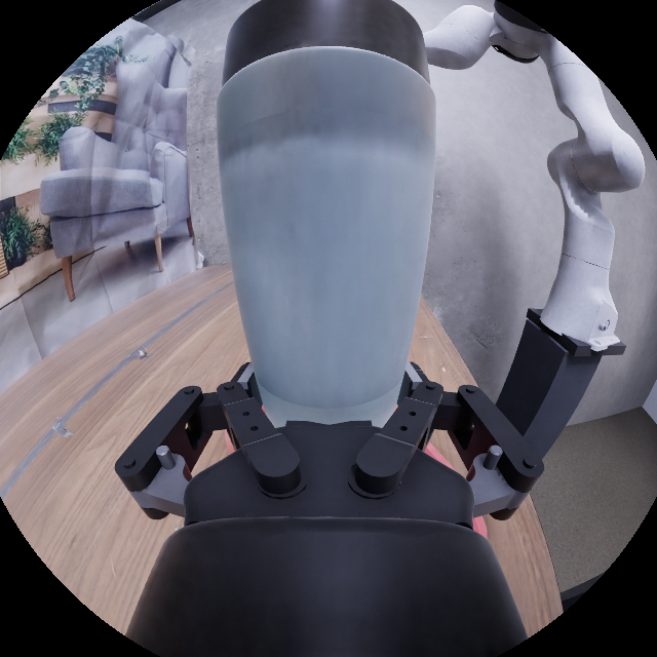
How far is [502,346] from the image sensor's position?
0.898 meters

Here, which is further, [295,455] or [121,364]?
[121,364]

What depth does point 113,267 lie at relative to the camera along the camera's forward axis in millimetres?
473

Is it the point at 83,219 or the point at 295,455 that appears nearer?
the point at 295,455

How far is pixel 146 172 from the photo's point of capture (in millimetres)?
511

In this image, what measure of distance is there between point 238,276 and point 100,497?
0.216 meters

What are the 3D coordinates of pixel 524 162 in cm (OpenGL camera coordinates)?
(71.4, 60.5, -59.0)

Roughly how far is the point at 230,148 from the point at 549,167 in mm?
613

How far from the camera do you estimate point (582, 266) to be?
27.0 cm

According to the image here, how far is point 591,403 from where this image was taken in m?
0.951

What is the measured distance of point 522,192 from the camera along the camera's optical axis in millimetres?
642

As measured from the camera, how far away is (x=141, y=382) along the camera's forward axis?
0.826 feet

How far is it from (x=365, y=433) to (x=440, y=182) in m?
0.882

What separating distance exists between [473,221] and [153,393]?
0.966m

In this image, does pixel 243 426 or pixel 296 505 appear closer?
pixel 296 505

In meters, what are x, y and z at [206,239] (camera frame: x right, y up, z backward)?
(-0.475, 0.347, -0.874)

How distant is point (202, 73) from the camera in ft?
1.846
